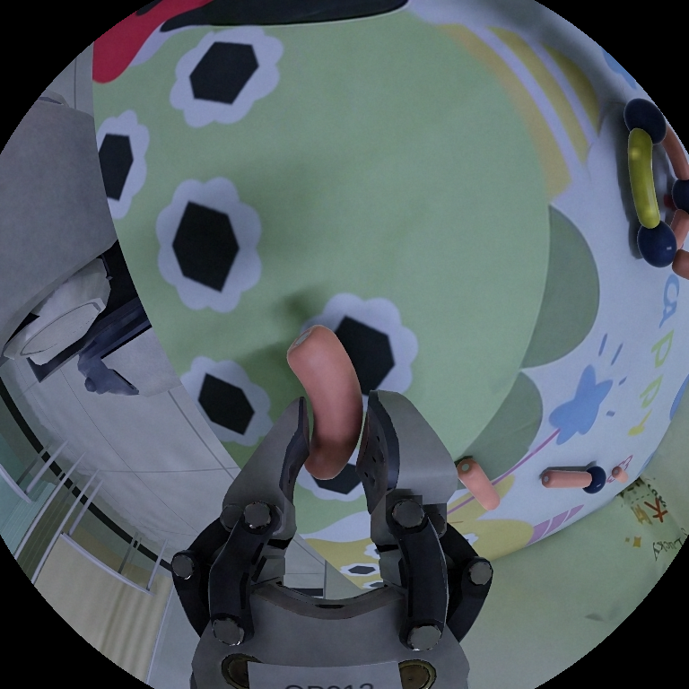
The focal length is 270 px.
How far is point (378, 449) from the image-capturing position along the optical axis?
0.08m

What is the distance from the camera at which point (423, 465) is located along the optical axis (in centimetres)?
6.0

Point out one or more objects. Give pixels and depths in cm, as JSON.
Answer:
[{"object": "pink curved stick", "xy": [335, 379], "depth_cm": 8.4}, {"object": "straight pink stick", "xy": [480, 486], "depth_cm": 17.4}]

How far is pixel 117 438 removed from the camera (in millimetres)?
1076

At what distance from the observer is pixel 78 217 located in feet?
0.34

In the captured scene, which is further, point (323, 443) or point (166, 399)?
point (166, 399)

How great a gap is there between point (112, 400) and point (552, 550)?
1647mm

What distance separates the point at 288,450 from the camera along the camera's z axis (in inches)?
3.19

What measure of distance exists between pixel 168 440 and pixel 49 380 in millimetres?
997

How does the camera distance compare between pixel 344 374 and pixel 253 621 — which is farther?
pixel 344 374

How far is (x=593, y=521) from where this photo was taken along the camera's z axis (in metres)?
0.27

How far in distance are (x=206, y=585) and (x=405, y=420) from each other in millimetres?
77

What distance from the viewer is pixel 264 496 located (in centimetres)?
7.0

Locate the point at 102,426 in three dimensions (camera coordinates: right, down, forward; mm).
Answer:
(-1363, 463, 1048)

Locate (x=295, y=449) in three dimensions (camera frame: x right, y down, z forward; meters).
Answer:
(-0.016, 0.035, 0.085)

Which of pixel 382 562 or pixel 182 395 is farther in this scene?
pixel 182 395

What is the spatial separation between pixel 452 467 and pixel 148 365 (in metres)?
0.58

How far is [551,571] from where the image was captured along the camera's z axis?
0.25 meters
